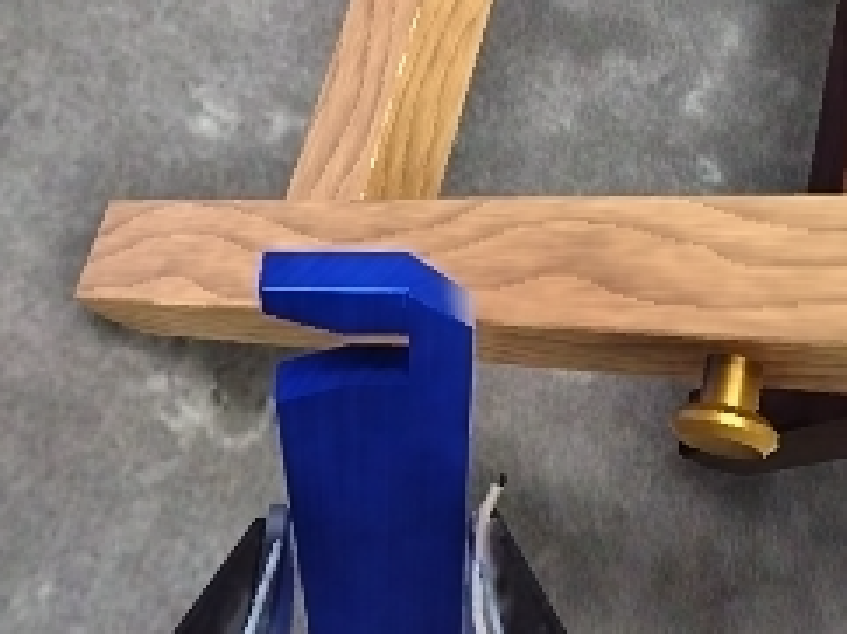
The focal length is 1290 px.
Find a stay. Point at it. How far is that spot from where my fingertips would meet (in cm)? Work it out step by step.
Where the fingertips would meet: at (378, 552), depth ≈ 12.2 cm
Stay: at (348, 499), depth ≈ 11.5 cm
Forward = object depth − fingertip depth = 11.5 − 12.2 = -0.7 cm
Right of the fingertips ≈ -0.2 cm
Down from the fingertips ≈ -0.7 cm
Distance = √(forward² + right² + down²) = √((-0.7)² + (-0.2)² + (-0.7)²) = 1.0 cm
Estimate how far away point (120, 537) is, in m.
0.198
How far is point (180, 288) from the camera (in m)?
0.181
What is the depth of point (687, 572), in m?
0.258
